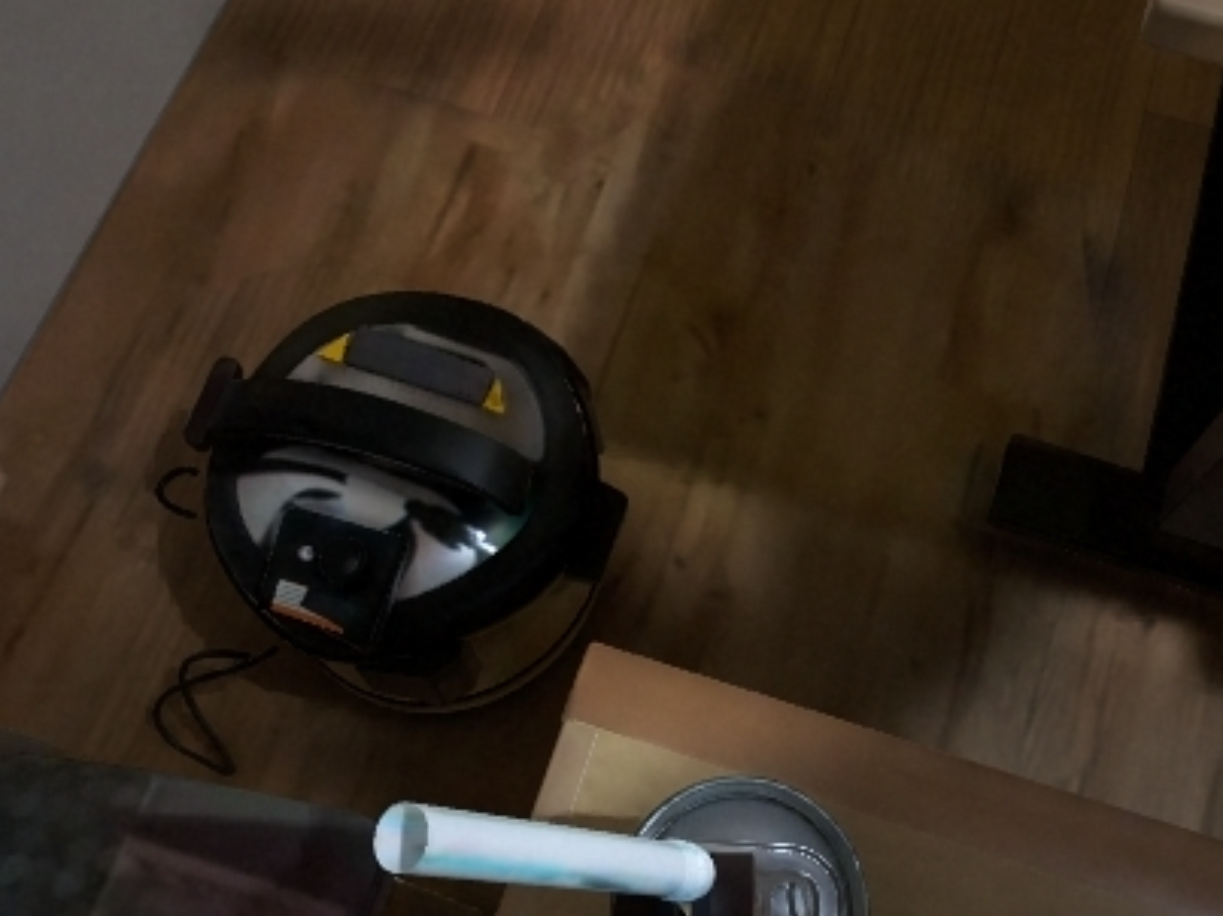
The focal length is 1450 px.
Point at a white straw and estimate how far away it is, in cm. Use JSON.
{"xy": [550, 862], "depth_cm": 13.9}
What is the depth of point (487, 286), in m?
1.33
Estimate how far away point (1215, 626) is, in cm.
120.9
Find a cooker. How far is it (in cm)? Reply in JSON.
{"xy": [441, 562], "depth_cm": 97.2}
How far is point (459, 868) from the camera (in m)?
0.13
